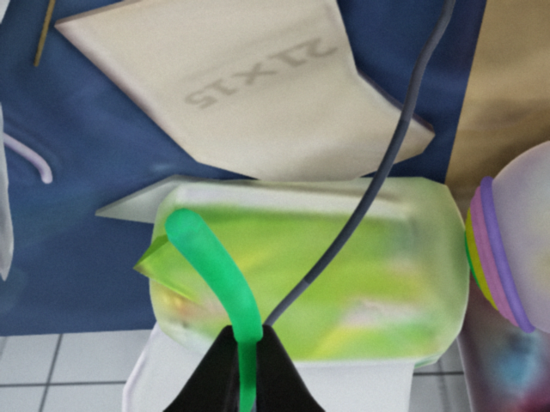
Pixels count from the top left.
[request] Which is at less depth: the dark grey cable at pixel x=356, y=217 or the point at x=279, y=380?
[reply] point at x=279, y=380
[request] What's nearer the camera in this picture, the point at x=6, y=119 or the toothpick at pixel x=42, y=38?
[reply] toothpick at pixel x=42, y=38
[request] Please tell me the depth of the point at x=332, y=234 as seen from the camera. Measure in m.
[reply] 0.272
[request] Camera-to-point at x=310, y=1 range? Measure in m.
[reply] 0.219
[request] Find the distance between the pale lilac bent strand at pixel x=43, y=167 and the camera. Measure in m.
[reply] 0.294
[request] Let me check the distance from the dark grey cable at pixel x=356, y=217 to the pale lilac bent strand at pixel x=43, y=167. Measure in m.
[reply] 0.183
